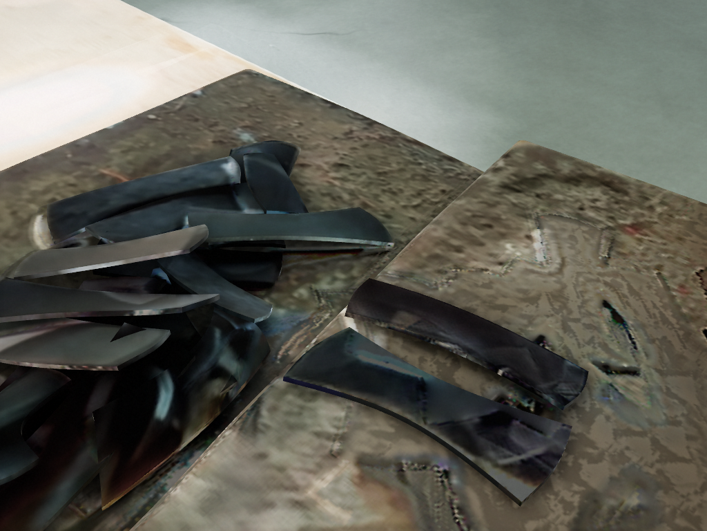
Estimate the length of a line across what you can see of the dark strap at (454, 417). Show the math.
Actual span ≈ 5.9 cm
Opposite edges: (316, 344), (554, 470)
Apparent span = √((554 − 316)² + (470 − 344)²) = 269 px
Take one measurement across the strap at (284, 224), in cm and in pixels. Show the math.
Actual span ≈ 6.0 cm
Opposite edges: (187, 222), (385, 227)
Apparent span = √((385 − 187)² + (227 − 222)²) = 198 px
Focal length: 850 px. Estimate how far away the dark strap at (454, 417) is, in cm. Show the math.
Distance = focal length × actual span ÷ apparent span = 850 × 5.9 ÷ 269 = 18.6 cm
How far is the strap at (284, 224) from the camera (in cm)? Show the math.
Distance = focal length × actual span ÷ apparent span = 850 × 6.0 ÷ 198 = 25.8 cm
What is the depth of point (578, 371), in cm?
19.5
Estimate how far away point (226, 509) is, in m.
0.162
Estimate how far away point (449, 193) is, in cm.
28.4
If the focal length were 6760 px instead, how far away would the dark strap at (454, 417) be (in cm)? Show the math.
Distance = focal length × actual span ÷ apparent span = 6760 × 5.9 ÷ 269 = 148.3 cm
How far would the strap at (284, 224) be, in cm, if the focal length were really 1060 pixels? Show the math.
Distance = focal length × actual span ÷ apparent span = 1060 × 6.0 ÷ 198 = 32.1 cm
